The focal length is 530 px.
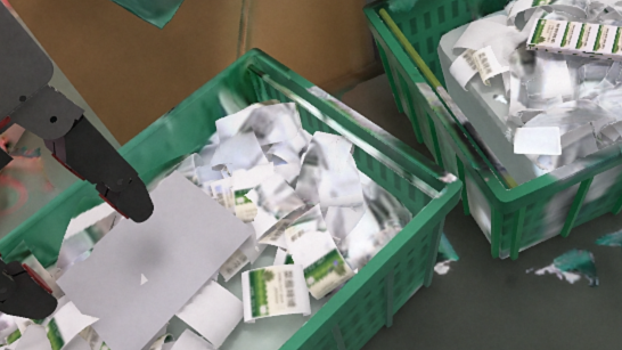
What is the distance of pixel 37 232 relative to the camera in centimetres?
69.0

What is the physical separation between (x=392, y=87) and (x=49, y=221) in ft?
1.86

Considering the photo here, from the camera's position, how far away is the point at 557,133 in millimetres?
593

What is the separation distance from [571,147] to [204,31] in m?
0.56

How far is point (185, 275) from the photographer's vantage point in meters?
0.59

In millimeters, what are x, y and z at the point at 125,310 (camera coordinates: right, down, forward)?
(-202, 148, 580)

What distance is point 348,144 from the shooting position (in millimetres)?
665

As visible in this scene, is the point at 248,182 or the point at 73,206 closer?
the point at 248,182

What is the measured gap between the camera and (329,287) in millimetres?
573

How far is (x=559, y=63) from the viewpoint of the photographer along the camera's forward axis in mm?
711

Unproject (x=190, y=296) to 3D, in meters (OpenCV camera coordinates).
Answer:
(-0.129, 0.131, 0.572)

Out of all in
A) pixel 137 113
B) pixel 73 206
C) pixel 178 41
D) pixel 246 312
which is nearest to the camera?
pixel 246 312

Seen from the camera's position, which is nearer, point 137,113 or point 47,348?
point 47,348

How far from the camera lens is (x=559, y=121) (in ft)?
2.13

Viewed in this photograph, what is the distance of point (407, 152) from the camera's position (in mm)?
616

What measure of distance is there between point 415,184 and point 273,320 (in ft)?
0.72

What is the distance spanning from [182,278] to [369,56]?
614 mm

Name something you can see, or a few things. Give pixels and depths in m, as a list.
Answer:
- sticker sheet (180,236): 0.620 m
